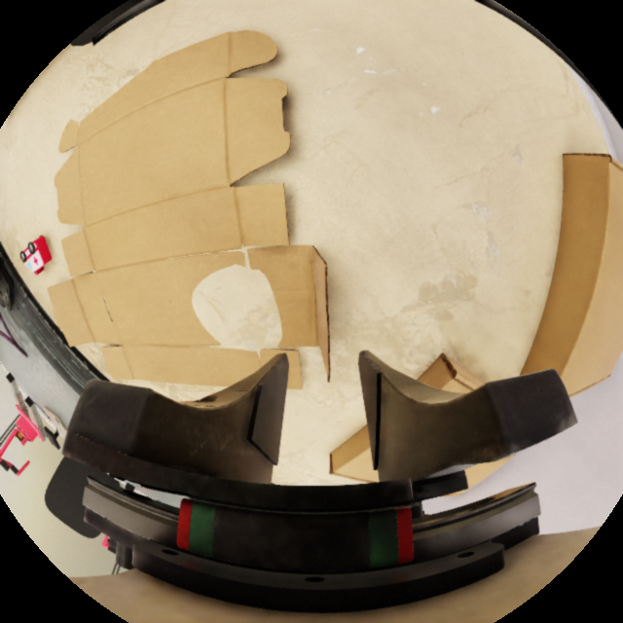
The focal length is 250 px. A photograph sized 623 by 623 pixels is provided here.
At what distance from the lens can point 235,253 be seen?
0.608 feet

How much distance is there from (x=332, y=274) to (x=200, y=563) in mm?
186

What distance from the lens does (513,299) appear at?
0.190 meters

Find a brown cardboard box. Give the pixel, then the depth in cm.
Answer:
[189,136], 13.8 cm

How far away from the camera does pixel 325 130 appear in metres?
0.142

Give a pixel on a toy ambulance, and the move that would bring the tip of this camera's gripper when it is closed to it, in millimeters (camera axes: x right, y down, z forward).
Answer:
(37,256), offset (-345, -90, 26)

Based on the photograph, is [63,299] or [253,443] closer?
[253,443]

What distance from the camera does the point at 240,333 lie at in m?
0.219

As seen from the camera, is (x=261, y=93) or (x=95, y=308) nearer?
(x=261, y=93)

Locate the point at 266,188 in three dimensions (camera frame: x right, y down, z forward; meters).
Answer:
(-0.031, -0.084, 0.153)

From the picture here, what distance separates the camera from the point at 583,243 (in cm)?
12.2

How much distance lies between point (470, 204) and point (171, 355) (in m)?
0.315

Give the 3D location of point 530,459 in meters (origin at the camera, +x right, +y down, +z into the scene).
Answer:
(0.357, 0.243, 0.241)

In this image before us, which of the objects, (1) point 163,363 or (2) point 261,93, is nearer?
(2) point 261,93

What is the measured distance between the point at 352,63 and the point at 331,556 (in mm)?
229

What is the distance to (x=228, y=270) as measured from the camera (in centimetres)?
19.2

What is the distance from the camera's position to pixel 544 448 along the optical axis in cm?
23.1

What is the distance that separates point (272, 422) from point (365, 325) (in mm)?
129

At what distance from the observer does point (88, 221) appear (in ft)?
0.546
